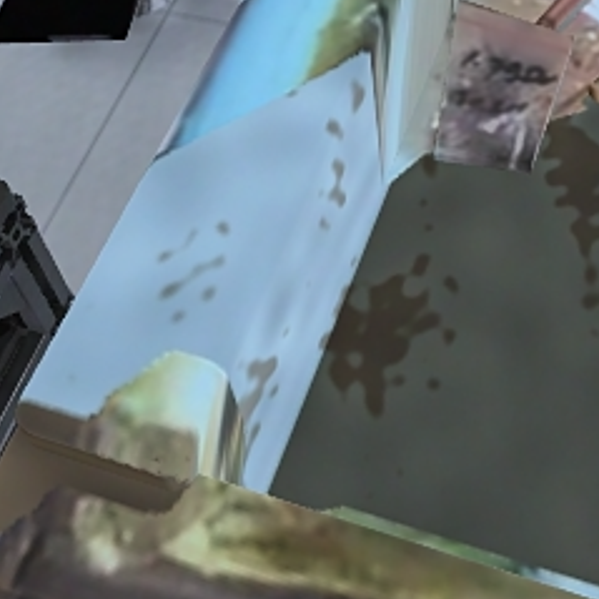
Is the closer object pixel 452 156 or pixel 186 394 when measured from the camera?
pixel 186 394

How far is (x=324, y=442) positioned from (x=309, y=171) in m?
0.059

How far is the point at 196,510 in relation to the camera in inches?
7.43

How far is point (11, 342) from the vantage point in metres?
0.625

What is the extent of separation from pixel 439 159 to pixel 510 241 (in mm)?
28

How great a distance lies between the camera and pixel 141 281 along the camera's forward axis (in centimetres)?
20.2

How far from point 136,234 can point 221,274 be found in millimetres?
19

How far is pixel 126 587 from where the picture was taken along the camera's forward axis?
0.183 meters

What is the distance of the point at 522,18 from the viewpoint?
0.292 meters

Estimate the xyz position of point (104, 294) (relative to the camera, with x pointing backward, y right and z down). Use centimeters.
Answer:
(-20.1, -3.5, -0.1)

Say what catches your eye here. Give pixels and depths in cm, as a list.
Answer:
- black rectangular box [61, 11]: 113.0 cm

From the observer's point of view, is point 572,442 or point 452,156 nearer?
point 572,442

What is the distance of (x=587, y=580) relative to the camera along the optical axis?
0.215 metres

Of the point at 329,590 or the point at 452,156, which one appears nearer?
the point at 329,590

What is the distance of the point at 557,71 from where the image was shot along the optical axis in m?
0.274

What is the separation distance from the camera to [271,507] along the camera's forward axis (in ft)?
0.615

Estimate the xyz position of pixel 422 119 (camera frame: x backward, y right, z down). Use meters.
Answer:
(-0.278, 0.031, -0.045)
